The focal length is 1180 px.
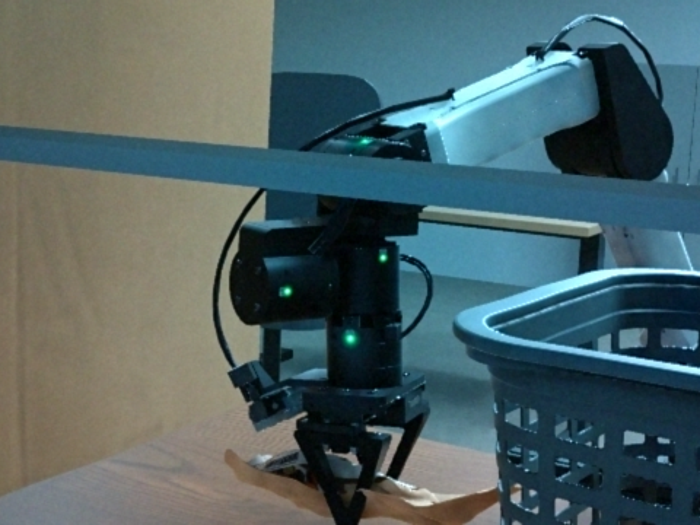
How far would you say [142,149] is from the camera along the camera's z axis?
457 millimetres

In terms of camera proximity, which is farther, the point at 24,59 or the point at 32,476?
the point at 32,476

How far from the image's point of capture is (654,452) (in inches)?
32.84

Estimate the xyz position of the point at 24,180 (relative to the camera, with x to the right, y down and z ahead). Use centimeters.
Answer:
(-29.9, -7.6, 108.7)

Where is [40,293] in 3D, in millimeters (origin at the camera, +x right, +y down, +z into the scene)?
(-293, 30, 1122)

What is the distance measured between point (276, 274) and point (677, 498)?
1.084ft

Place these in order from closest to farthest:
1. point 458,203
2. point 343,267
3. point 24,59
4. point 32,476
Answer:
point 458,203, point 343,267, point 24,59, point 32,476

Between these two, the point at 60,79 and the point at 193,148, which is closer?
the point at 193,148

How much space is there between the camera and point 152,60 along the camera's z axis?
1.208m

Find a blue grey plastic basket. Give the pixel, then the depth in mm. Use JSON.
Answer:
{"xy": [686, 404], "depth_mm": 561}

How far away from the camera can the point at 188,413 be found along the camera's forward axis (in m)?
1.346

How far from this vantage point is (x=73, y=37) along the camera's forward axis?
111.1 cm

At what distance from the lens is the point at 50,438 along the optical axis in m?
1.160

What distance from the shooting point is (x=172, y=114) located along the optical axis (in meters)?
1.249

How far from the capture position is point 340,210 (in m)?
0.824

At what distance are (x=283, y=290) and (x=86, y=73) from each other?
43.2 centimetres

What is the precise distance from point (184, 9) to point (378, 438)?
60.0 centimetres

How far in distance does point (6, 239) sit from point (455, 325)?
57.7cm
